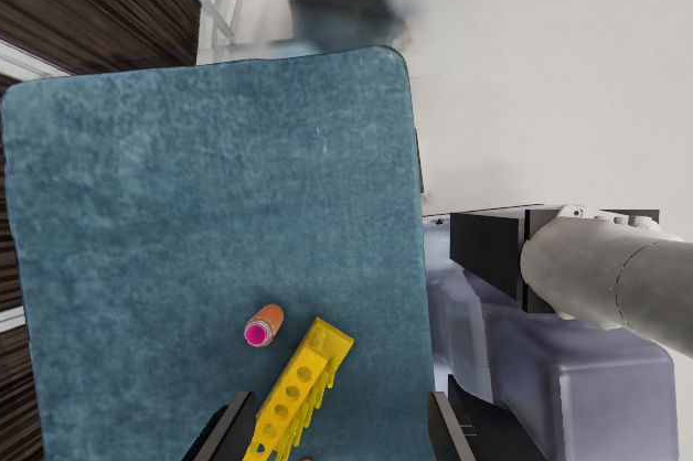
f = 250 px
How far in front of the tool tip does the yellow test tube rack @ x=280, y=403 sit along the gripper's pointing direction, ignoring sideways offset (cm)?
approx. 21.3 cm
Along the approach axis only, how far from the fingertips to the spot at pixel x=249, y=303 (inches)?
approx. 11.9 in
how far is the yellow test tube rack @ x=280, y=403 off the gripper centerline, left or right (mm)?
100 mm to the left
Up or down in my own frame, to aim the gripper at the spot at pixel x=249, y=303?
down
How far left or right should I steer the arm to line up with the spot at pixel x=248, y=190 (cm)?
17.9 cm to the left
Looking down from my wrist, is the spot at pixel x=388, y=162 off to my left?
no
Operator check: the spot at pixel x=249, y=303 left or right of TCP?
left
